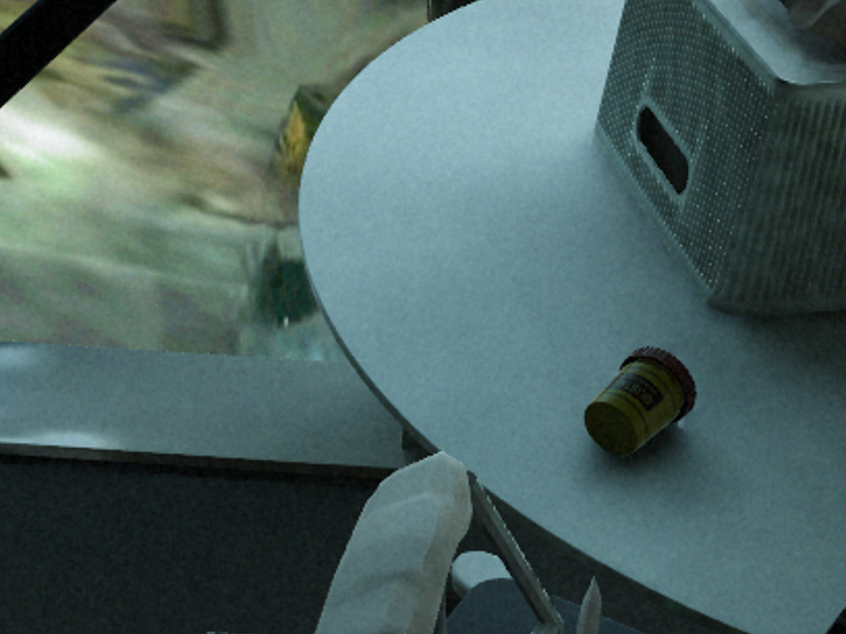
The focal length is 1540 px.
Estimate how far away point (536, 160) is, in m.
1.172
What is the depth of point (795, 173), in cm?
95.5
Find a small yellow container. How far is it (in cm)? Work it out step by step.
Pixel: (647, 373)
Edges: (597, 445), (679, 362)
Apparent span = sqrt((679 - 597)^2 + (445 - 362)^2) = 117 px
Actual span: about 6.7 cm
Depth = focal length * actual span / apparent span = 1540 * 6.7 / 117 = 88.2 cm
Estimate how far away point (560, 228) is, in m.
1.097
